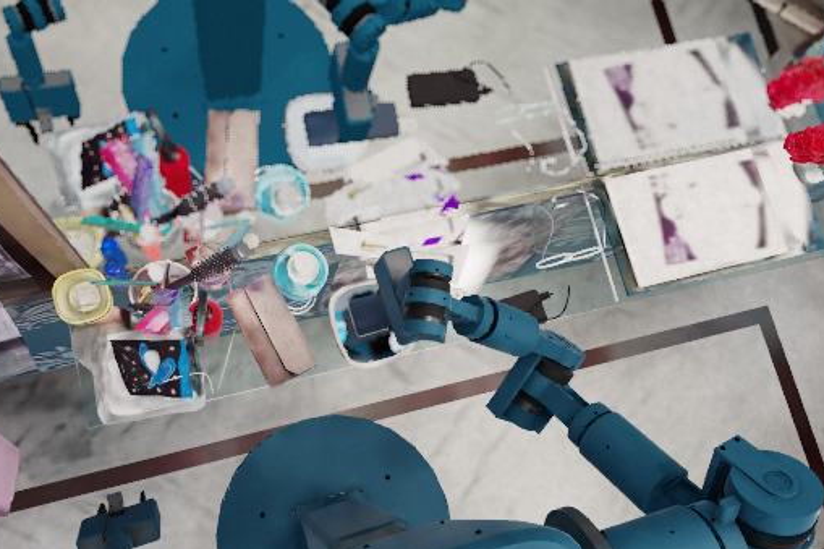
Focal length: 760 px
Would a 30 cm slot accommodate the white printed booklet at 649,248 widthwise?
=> Yes.
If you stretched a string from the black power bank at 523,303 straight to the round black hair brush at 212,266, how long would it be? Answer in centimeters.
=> 57 cm.
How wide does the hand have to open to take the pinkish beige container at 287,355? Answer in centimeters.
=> 9 cm.
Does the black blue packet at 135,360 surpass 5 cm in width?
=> Yes.
